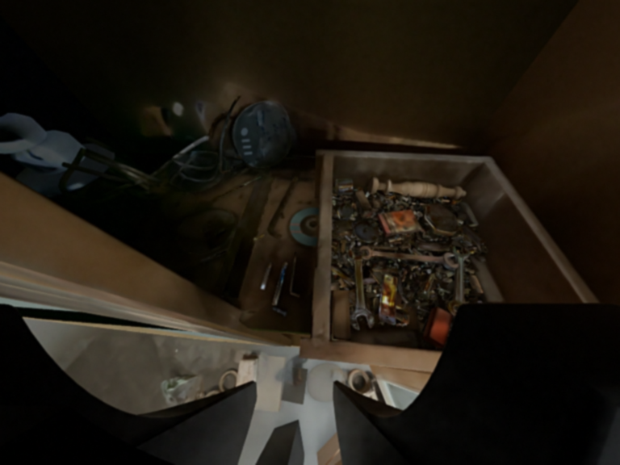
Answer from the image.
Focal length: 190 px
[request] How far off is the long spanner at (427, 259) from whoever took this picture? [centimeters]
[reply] around 29.2 centimeters
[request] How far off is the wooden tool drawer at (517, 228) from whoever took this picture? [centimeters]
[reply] around 26.4 centimeters
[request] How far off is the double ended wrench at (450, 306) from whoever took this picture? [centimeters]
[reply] around 25.9 centimeters
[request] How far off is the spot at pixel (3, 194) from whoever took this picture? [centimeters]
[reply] around 7.2 centimeters
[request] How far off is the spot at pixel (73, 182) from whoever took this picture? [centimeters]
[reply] around 32.5 centimeters
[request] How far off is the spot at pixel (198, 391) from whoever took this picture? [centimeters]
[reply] around 110.0 centimeters
